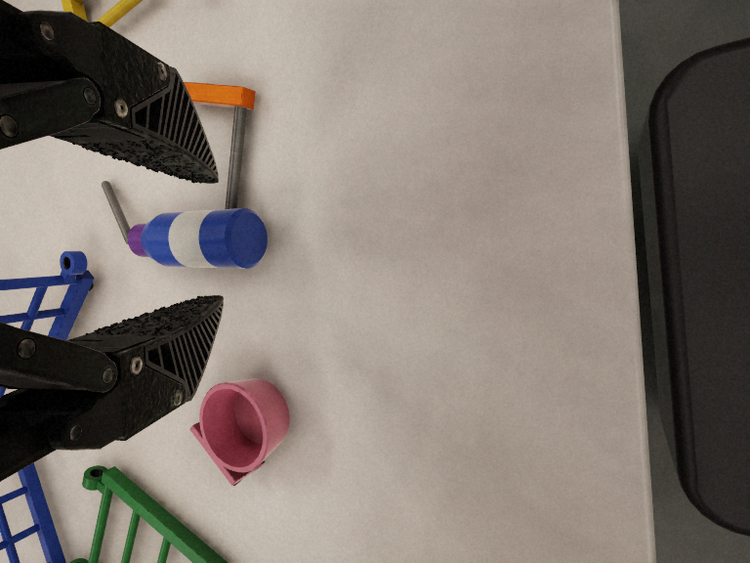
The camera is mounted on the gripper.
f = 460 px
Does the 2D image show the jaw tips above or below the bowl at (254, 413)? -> above
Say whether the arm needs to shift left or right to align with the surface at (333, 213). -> right
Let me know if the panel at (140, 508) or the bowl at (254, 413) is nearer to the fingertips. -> bowl
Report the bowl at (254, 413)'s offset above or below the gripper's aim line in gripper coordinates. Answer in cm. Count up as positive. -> -8.9
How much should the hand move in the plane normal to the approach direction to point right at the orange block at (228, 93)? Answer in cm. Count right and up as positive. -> [-0.1, 7.0]
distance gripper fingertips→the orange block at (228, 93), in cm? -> 7.3
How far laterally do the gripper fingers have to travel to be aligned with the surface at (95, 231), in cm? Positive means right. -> -11.4
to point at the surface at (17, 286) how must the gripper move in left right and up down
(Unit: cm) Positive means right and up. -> [-12.8, -2.5]
